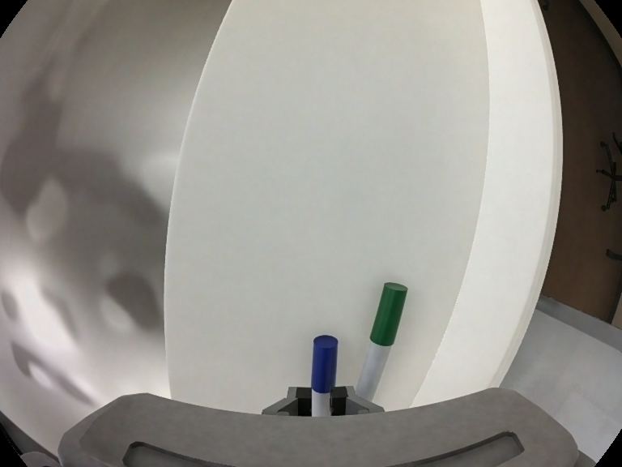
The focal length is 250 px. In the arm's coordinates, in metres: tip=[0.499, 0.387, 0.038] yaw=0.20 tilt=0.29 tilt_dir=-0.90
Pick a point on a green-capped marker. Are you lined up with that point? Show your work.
Green-capped marker: at (378, 352)
Going straight down, the gripper lands at: (316, 377)
Offset right in the image: about 0.044 m
Offset up in the image: about 0.017 m
Image right, in the arm's axes = (cos(yaw), sin(yaw)) = (cos(0.20), sin(0.20)) = (0.980, 0.199)
Image up, in the arm's axes = (-sin(yaw), cos(yaw)) = (-0.199, 0.980)
Move = offset right * image right + offset up * image up = 0.044 * (0.980, 0.199) + 0.017 * (-0.199, 0.980) = (0.040, 0.025) m
Goal = tip + move = (0.499, 0.387) + (0.040, 0.025) = (0.539, 0.412) m
Distance to move = sqrt(0.040^2 + 0.025^2) = 0.047 m
Lined up (within 0.02 m)? 0.047 >= 0.02, so no
